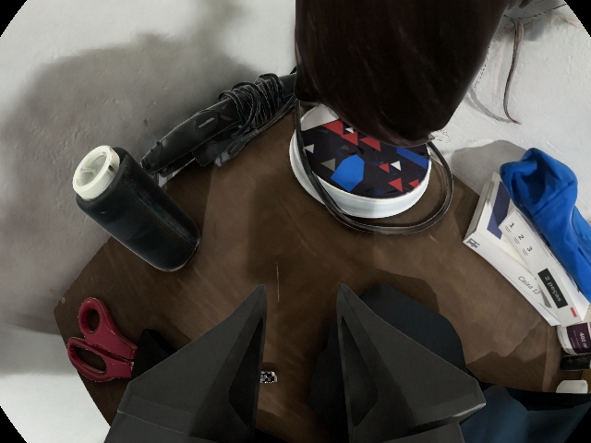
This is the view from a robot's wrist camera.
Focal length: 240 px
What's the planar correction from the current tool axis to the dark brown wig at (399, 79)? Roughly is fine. Right: 2in and up: 4in.
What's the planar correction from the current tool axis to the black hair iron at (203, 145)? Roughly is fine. Left: 4in and up: 2in.
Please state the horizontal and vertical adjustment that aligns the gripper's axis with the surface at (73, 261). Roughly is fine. Left: 11in and down: 2in.
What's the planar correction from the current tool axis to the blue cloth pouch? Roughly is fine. Right: 8in and up: 2in.
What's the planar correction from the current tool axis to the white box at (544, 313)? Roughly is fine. Right: 11in and down: 3in.
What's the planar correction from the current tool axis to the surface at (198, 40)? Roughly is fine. Left: 4in and up: 6in.
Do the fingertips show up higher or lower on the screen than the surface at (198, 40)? Lower.
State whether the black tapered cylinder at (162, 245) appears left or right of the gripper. Left.
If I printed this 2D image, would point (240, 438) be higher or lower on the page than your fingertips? Lower.
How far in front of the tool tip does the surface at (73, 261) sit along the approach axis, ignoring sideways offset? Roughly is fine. 3in.
